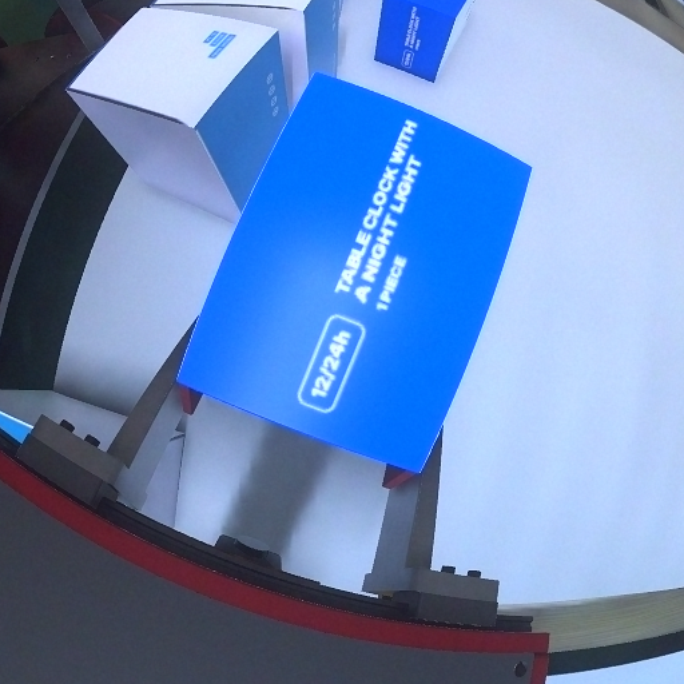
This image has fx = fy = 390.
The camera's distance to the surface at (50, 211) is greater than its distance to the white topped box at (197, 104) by 9.8 inches.
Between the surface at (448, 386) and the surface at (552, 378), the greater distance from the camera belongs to the surface at (552, 378).
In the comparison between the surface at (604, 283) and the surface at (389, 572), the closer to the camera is the surface at (389, 572).
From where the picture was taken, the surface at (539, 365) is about 12.6 inches away.
